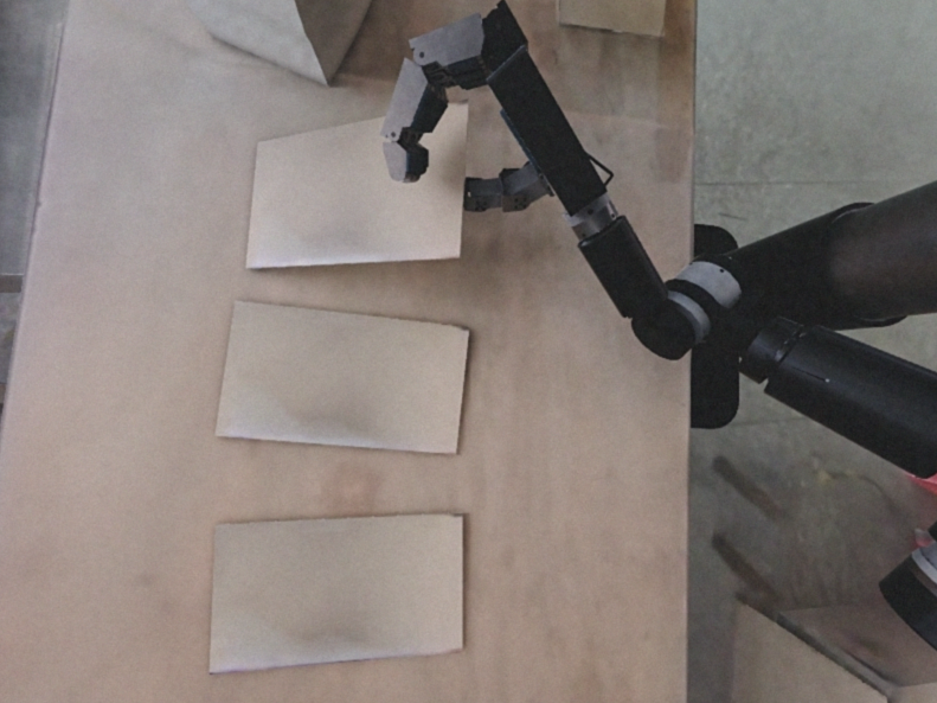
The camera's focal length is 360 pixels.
Taking its longest dimension, the cardboard sheet at x=402, y=387 measures about three hundred eleven millimetres.
From the image, the width of the cardboard sheet at x=402, y=387 is estimated at one hundred seventy-five millimetres.
